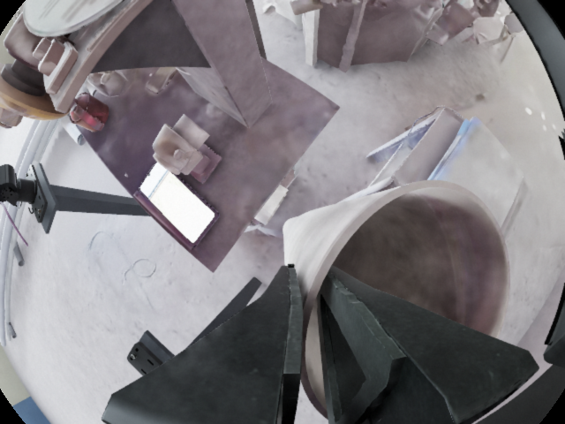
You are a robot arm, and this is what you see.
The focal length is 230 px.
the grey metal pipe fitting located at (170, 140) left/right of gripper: left
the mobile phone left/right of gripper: left
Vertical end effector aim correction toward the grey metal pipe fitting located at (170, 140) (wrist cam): up
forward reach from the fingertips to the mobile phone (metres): 0.282
